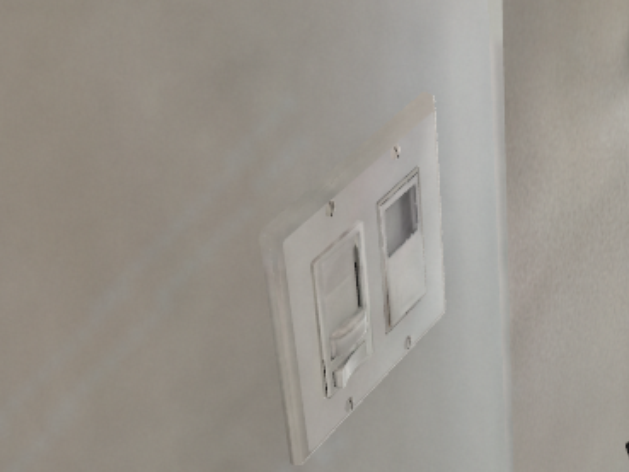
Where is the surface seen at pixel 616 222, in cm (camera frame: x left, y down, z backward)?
(-11.0, -0.5, -51.4)

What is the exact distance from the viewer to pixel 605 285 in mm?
528

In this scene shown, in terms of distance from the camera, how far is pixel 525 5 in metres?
0.44

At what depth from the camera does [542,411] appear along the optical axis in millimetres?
548

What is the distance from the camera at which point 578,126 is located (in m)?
0.48

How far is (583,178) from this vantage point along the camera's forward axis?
492mm

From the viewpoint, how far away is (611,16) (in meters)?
0.46

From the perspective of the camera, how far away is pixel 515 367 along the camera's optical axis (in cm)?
52.8

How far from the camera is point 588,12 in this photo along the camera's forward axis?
454 mm
